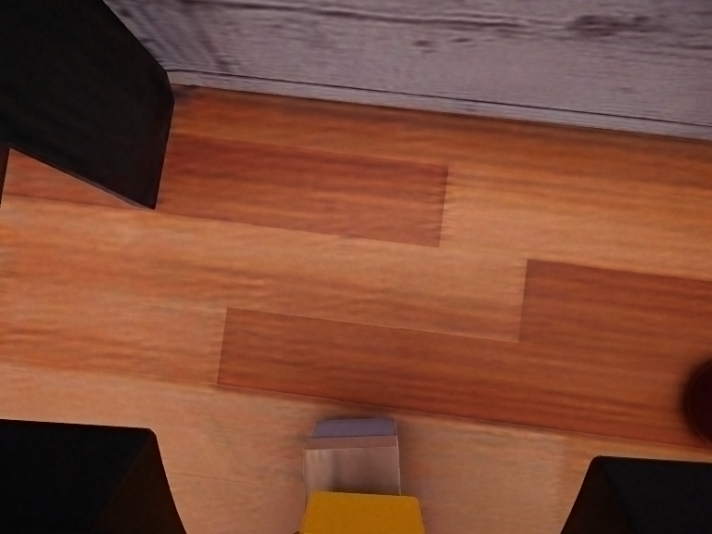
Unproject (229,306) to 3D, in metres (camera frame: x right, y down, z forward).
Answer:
(-0.046, 0.014, 0.219)

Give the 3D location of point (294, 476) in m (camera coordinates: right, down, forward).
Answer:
(-0.022, 0.074, 0.215)

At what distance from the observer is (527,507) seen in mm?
212

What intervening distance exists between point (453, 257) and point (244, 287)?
0.076 meters

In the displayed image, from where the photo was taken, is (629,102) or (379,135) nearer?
(629,102)

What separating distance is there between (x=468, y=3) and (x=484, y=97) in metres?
0.063

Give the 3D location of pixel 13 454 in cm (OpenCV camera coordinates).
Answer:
(-2.6, 1.4, 4.6)

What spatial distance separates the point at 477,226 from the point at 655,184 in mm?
65

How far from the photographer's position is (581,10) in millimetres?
140

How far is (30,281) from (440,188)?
154 millimetres

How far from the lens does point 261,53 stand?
0.187 meters

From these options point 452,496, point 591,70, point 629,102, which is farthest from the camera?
point 452,496

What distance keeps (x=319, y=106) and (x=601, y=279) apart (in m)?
0.119

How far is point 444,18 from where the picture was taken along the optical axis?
151 millimetres

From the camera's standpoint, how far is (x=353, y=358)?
0.217 m

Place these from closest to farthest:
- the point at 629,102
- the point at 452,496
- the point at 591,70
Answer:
the point at 591,70 < the point at 629,102 < the point at 452,496

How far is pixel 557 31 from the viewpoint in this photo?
5.97 inches

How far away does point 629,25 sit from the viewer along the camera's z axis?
144 mm

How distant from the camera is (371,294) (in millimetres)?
218

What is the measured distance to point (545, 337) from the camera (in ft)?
0.708

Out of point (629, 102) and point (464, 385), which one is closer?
point (629, 102)

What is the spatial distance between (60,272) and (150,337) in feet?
0.136
